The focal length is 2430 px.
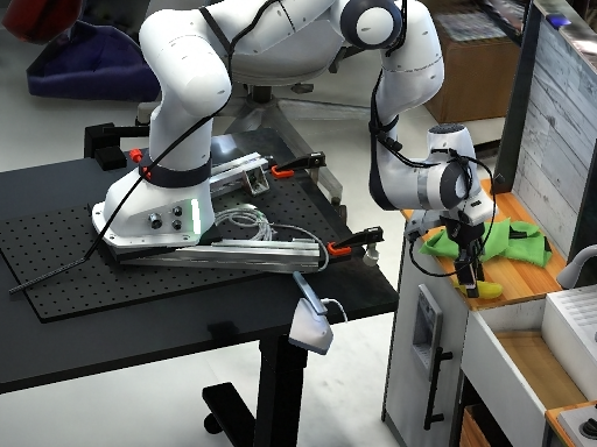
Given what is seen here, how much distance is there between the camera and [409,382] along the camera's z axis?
508.6 cm

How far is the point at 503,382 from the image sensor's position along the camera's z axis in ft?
15.140

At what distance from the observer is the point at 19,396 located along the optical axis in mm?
5256

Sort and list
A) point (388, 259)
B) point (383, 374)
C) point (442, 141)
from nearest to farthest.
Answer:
point (442, 141) < point (383, 374) < point (388, 259)

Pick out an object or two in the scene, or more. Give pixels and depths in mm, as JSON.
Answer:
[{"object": "tap", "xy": [574, 271], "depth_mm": 4542}, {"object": "green cloth", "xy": [513, 239], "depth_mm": 4864}]

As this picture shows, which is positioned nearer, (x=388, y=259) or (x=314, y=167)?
(x=314, y=167)

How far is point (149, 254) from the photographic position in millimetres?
4385

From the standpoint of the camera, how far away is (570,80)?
4.715 metres

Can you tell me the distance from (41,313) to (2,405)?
992mm

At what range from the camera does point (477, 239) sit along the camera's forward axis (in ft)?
15.518

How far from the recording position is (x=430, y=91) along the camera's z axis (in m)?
4.390

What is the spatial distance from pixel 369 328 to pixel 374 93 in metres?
1.197

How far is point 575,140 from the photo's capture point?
473.7 centimetres

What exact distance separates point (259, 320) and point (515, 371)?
539 millimetres

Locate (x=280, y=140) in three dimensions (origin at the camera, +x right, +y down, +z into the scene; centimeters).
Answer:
(-3.6, -16.5, 481.7)

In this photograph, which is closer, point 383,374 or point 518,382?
point 518,382

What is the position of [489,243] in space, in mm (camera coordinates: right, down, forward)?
(378, 40, 4821)

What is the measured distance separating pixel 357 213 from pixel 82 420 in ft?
3.402
